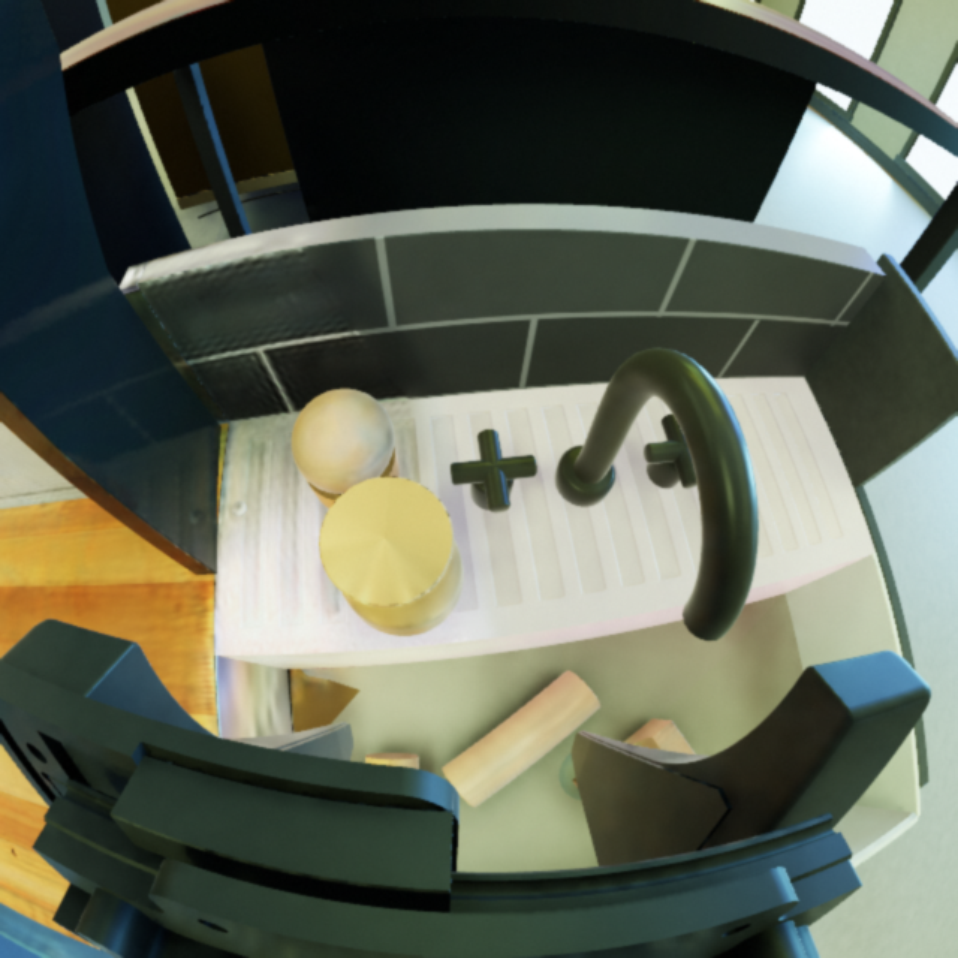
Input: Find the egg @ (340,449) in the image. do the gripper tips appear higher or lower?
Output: lower
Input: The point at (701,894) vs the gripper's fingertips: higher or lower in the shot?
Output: lower
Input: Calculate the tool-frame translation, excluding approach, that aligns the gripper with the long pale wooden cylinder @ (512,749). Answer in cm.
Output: 2.3 cm to the right, then 7.4 cm down
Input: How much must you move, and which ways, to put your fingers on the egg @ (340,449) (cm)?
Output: 4.4 cm to the left, then 8.3 cm up, then 5.7 cm forward
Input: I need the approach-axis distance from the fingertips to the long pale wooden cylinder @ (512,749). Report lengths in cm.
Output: 5.4 cm
